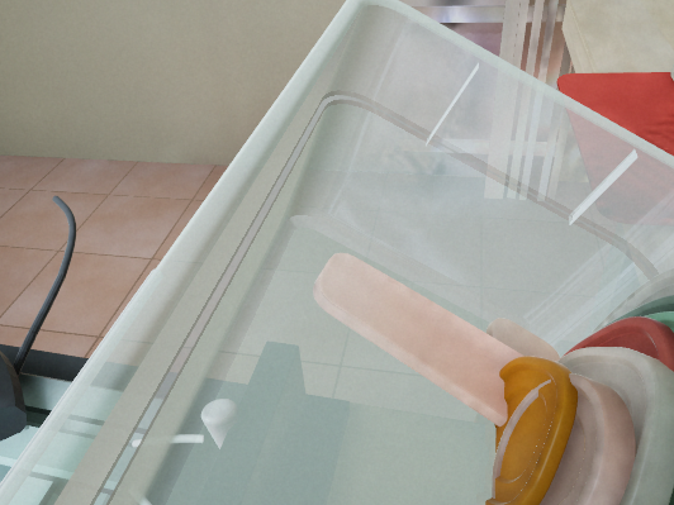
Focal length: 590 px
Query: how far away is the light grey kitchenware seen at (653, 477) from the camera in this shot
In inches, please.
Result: 7.2 in
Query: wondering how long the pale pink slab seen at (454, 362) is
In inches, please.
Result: 3.9 in
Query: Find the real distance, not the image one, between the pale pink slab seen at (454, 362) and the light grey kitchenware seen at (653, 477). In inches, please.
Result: 3.8 in
